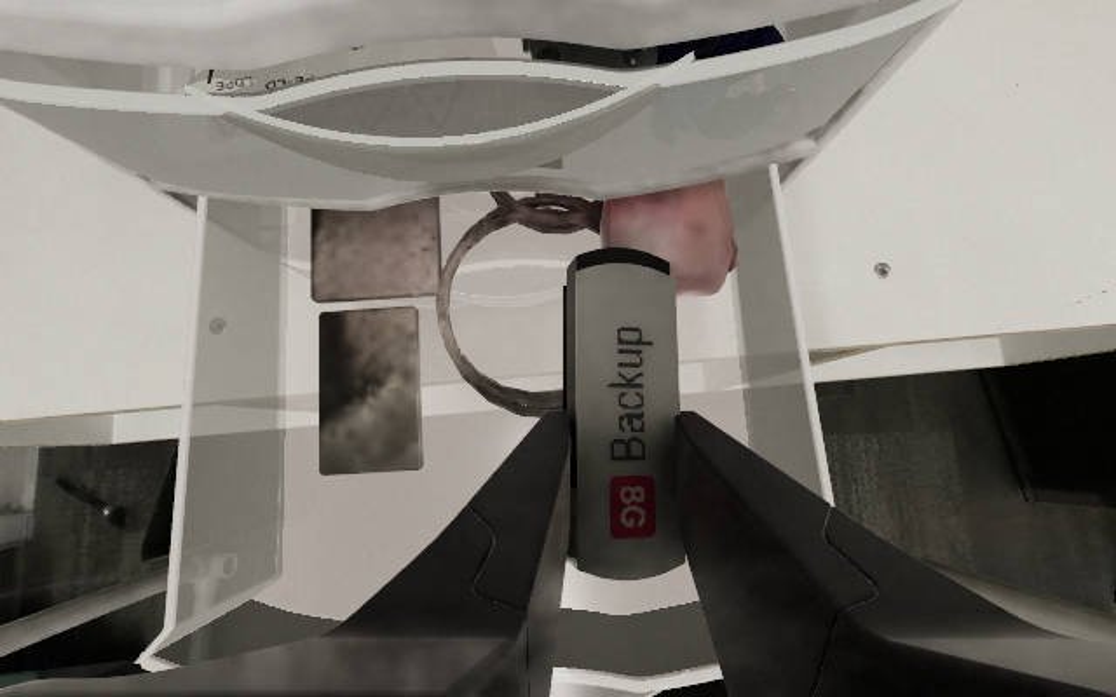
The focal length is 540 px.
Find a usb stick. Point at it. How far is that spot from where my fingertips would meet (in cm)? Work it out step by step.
Where the fingertips would meet: pixel (609, 436), depth ≈ 10.1 cm
Usb stick: pixel (616, 488), depth ≈ 9.0 cm
Forward = object depth - fingertip depth = 9.0 - 10.1 = -1.1 cm
Right of the fingertips ≈ 0.0 cm
Down from the fingertips ≈ 0.7 cm
Total distance = sqrt(forward^2 + right^2 + down^2) = sqrt((-1.1)^2 + 0.0^2 + 0.7^2) = 1.3 cm
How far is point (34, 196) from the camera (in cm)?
25.3
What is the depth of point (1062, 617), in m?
0.50
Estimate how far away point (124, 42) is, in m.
0.08
